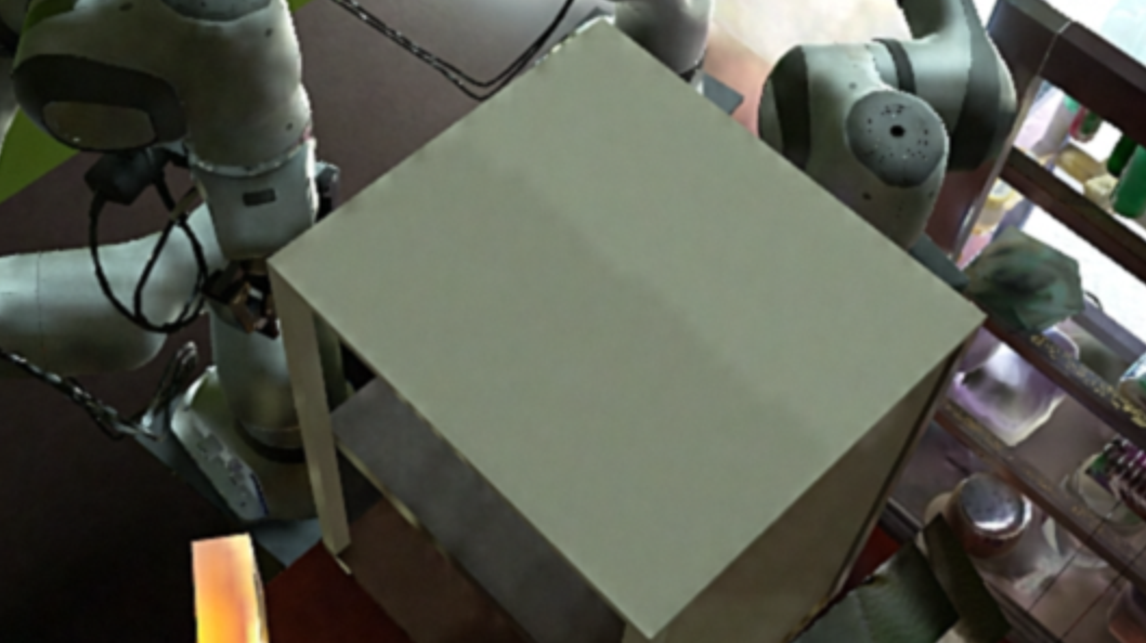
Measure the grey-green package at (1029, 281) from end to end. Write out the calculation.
Real span ≈ 11.8 cm
Opposite edges: (985, 247), (1073, 315)
Span in the image = √((1073 - 985)² + (315 - 247)²) = 111 px
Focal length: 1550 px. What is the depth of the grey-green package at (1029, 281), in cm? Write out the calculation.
Depth = focal length × real span / span in the image = 1550 × 11.8 / 111 = 164.8 cm
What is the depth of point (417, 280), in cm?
90.0
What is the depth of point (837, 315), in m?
0.889
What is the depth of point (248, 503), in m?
1.628
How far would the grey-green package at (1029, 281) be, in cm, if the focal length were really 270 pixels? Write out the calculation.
Depth = focal length × real span / span in the image = 270 × 11.8 / 111 = 28.7 cm
